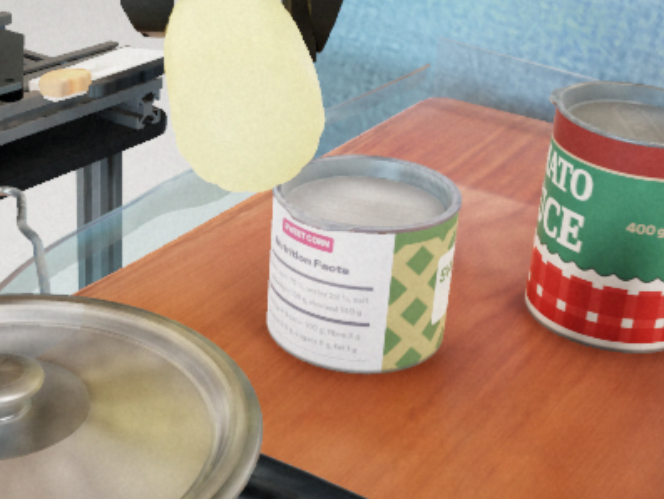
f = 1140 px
Q1. How far from the camera would you say the can located at (395, 257) is?
A. 0.371 m
B. 0.769 m
A1. A.

Q2. Compute the norm of the vector from the can located at (395, 257) to the spot at (487, 220).
A. 0.071 m
B. 0.151 m
C. 0.034 m
A2. B.

Q3. Does the spot at (596, 250) appear deeper in the image than the spot at (256, 37)?
A. No
B. Yes
A3. B.

Q4. nearer the camera? the spot at (377, 263) or the spot at (30, 486)
A. the spot at (30, 486)
B. the spot at (377, 263)
A4. A.

Q5. Give the depth of the spot at (494, 451) relative to the camera.
A. 0.357 m
B. 0.198 m
A5. A.

Q6. For this image, is the spot at (487, 220) less than 0.2 m away from the camera?
A. Yes
B. No
A6. B.

Q7. Please give distance of the spot at (30, 486) from the spot at (596, 250).
A. 0.150 m
B. 0.253 m
A7. B.

